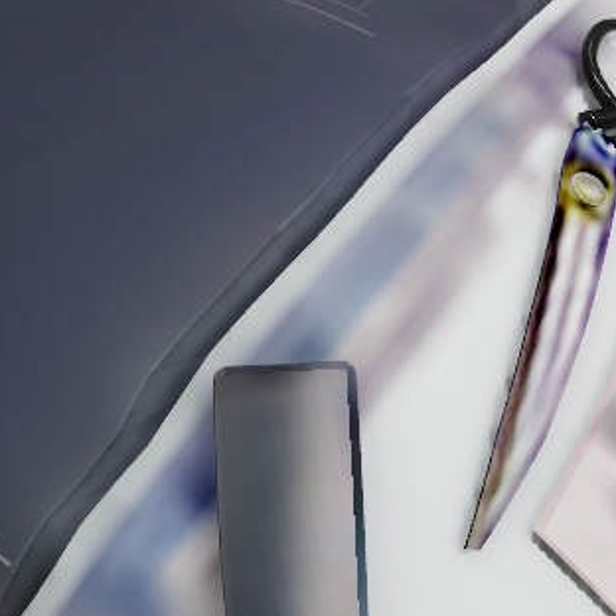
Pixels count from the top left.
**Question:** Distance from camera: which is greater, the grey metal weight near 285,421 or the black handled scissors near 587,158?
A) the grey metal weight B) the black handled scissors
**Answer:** B) the black handled scissors

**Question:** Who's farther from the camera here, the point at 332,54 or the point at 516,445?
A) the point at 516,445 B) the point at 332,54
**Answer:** B) the point at 332,54

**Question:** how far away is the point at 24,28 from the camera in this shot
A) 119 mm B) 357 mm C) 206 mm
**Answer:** C) 206 mm

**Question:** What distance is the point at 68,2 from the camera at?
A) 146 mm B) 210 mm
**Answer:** B) 210 mm

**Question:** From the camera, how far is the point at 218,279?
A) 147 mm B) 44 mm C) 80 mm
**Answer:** A) 147 mm

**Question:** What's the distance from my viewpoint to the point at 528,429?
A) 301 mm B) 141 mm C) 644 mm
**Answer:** B) 141 mm

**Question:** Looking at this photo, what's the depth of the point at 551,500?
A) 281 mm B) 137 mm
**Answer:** B) 137 mm

